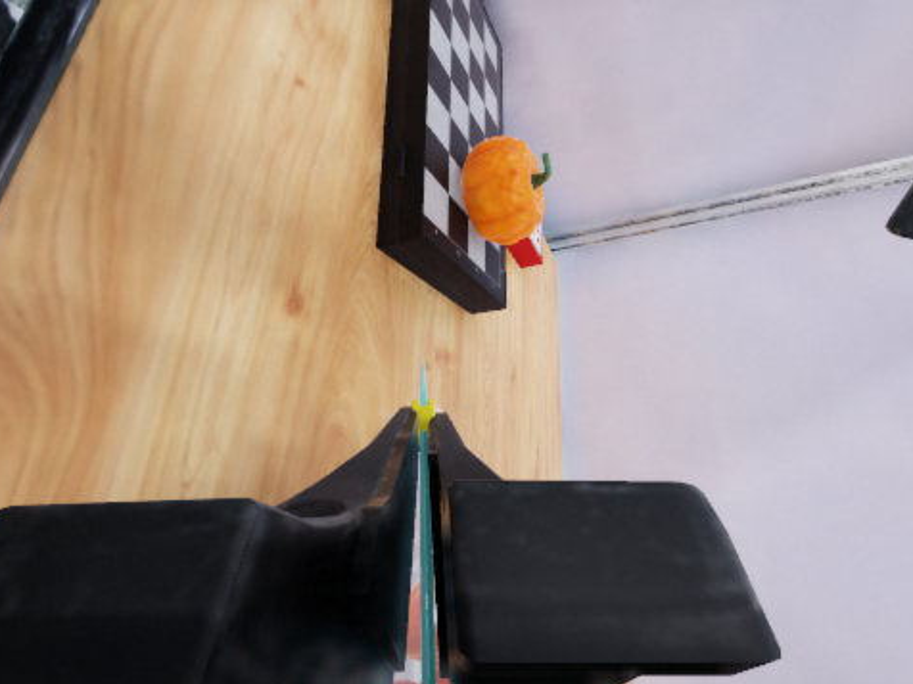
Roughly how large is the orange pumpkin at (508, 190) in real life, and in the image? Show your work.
Physical span ≈ 6.9 cm
Edges: (460, 181), (544, 198)
Apparent span = √((544 - 460)² + (198 - 181)²) = 86 px
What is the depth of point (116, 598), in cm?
2.9
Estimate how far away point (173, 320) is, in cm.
17.4
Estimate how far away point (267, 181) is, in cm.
22.4
